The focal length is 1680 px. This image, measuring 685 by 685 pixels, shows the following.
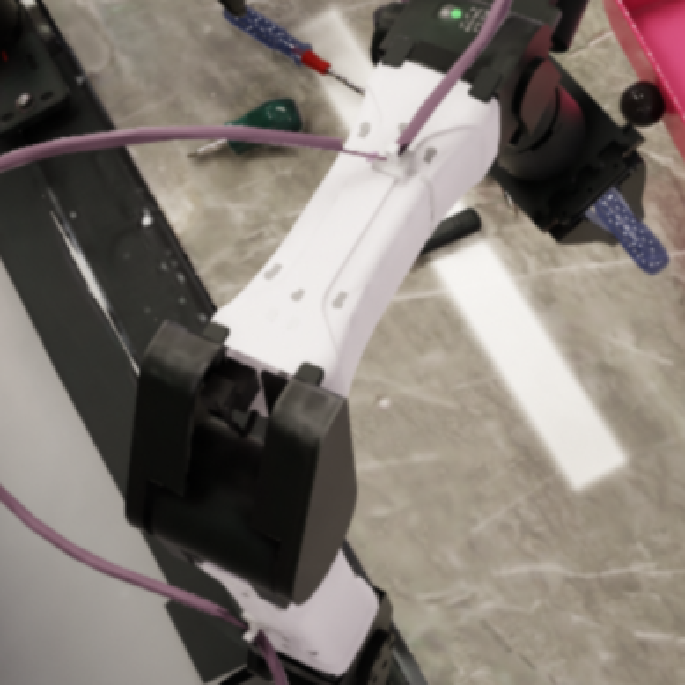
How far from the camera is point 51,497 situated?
1.234 meters

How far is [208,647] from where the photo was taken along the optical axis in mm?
1176

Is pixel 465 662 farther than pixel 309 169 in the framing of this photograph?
No

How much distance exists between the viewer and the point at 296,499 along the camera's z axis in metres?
0.734

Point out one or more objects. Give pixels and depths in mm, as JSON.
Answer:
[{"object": "blue screwdriver", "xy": [289, 44], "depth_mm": 1327}]

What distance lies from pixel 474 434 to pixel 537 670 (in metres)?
0.174

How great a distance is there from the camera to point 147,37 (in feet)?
4.497

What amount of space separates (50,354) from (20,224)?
115mm

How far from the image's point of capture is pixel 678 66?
1.145 meters

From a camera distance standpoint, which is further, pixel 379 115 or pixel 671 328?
pixel 671 328

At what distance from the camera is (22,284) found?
1300mm

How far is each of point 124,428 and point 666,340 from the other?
0.402 m

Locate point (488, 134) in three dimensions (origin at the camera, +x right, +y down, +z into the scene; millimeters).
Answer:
(70, -100, 807)

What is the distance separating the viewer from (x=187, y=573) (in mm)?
1197

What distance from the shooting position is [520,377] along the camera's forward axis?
1.219 metres

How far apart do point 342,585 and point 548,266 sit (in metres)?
0.398

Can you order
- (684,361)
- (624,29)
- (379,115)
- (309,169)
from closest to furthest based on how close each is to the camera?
(379,115) < (624,29) < (684,361) < (309,169)

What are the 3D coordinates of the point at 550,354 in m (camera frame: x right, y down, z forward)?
(0.151, 0.009, 1.222)
